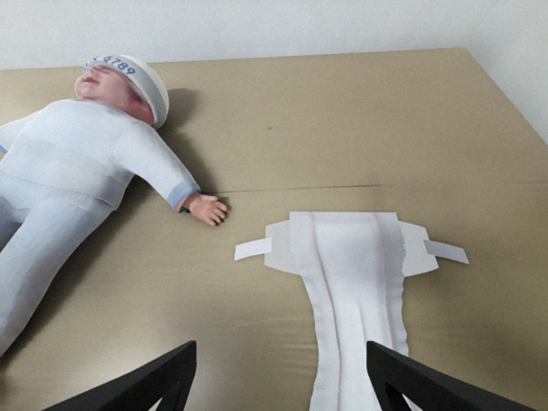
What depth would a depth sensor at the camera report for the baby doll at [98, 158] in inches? 10.3 inches.
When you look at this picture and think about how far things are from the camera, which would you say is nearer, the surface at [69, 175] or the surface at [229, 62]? The surface at [69, 175].
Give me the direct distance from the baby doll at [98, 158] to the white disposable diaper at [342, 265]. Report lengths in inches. 14.3 inches.
